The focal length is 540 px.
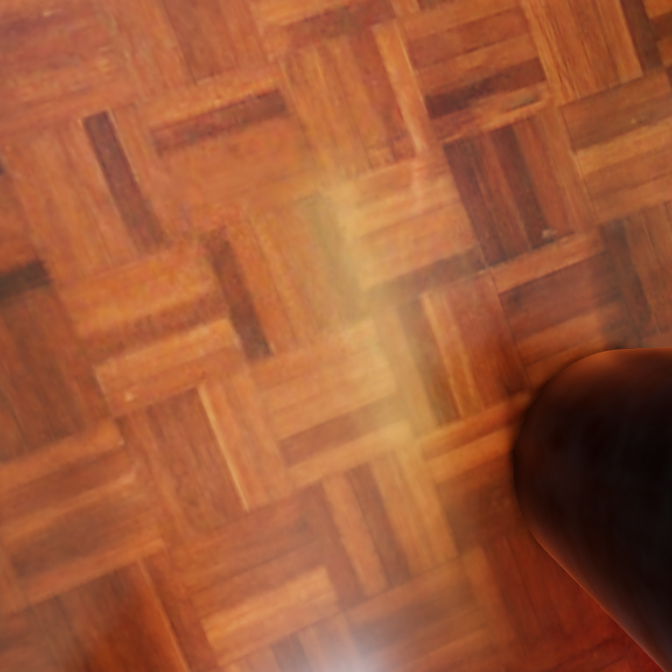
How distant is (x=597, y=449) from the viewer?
0.404 m

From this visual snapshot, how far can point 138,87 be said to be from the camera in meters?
0.477

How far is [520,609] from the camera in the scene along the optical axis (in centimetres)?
54.6

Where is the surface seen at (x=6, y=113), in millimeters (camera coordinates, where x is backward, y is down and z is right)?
(-462, -190, -282)

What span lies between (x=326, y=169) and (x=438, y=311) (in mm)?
171

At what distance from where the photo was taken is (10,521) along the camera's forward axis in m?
0.472

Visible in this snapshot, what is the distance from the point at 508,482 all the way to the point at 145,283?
0.398 meters

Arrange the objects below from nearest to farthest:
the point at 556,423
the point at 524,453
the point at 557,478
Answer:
the point at 557,478
the point at 556,423
the point at 524,453

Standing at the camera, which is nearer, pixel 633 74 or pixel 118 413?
pixel 118 413

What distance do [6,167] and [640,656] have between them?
0.779m

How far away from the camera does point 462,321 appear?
52.8 centimetres

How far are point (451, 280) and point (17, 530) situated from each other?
454 mm

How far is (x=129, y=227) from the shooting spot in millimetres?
479

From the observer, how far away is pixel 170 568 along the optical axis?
494 mm

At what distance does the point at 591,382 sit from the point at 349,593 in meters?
0.299

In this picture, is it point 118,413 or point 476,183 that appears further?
point 476,183

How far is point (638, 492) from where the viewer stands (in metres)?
0.347

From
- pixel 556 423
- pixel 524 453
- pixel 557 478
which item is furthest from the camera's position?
pixel 524 453

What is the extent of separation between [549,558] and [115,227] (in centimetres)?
52.8

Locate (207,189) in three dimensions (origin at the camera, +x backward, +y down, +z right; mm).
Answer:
(-488, -133, -116)

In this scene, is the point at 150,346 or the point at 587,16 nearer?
the point at 150,346

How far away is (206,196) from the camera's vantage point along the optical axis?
0.488 meters

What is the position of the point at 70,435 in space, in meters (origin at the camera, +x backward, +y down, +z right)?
(-0.477, 0.088, -0.235)
